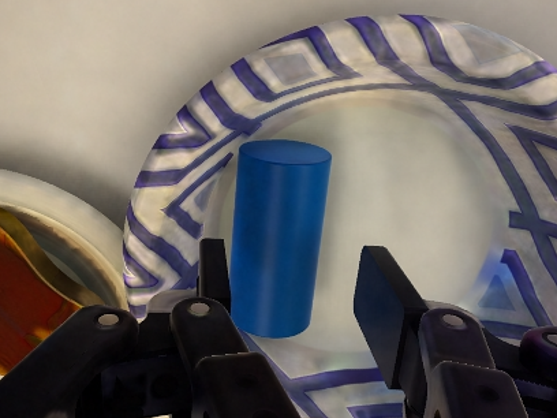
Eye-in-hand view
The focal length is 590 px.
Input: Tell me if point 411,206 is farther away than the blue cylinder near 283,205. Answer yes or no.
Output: Yes.
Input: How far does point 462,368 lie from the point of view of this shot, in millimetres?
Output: It's 106mm away.
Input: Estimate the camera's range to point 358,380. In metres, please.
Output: It's roughly 0.22m from the lens.
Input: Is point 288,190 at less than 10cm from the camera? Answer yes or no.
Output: No.
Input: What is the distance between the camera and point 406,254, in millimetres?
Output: About 219mm from the camera.
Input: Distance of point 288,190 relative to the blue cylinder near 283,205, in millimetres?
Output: It comes to 5mm.
